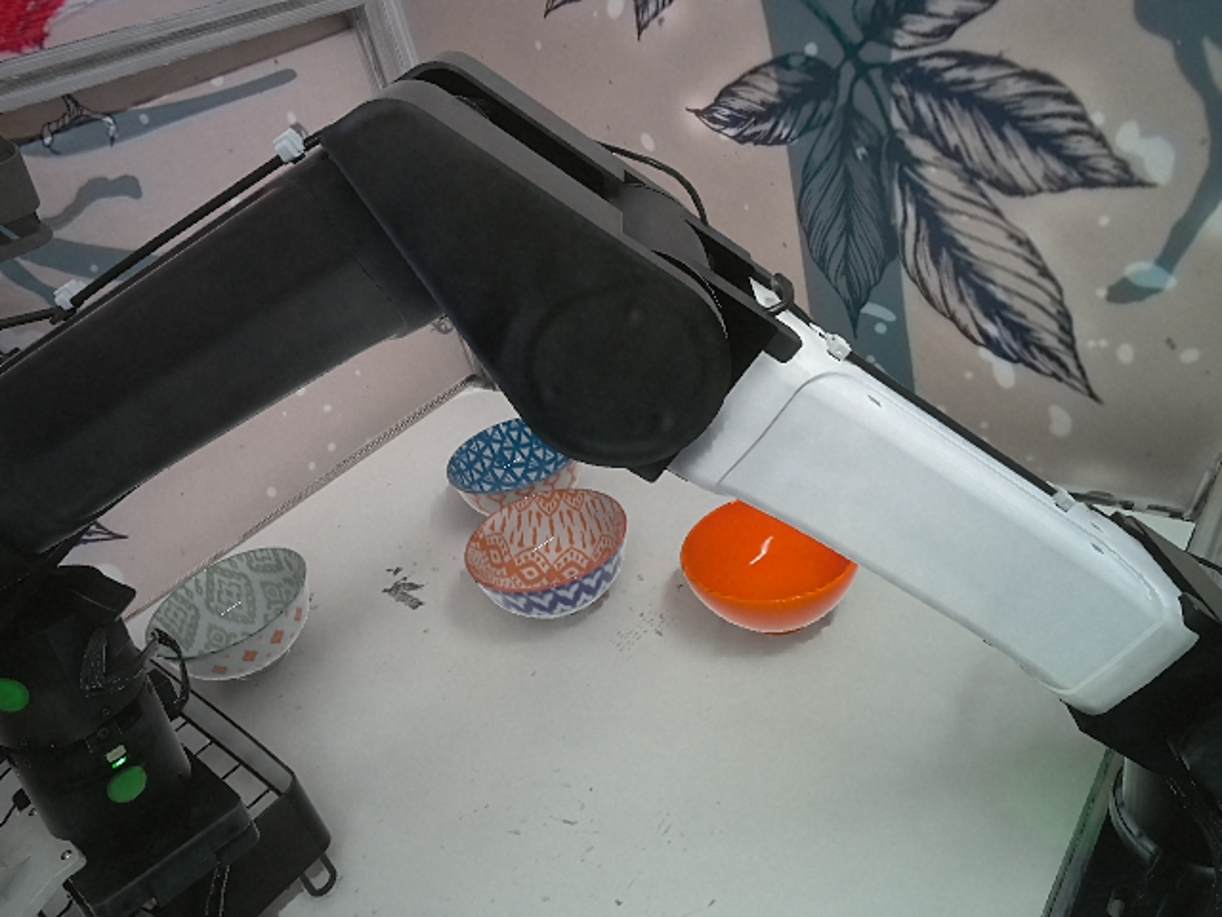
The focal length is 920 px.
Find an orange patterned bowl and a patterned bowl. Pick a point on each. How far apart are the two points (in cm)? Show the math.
Orange patterned bowl: at (583, 537), depth ≈ 68.9 cm
Patterned bowl: at (264, 621), depth ≈ 70.8 cm
Gap across the image ≈ 25.5 cm
Depth gap = 70.8 - 68.9 = 1.9 cm
Straight-line distance = √(gap across the image² + depth gap²) = √(25.5² + 1.9²) = 25.6 cm
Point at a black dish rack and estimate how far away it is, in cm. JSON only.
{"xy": [275, 864], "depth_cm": 47.1}
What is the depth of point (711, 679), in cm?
57.2
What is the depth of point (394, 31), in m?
0.886
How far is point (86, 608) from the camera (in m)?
0.350
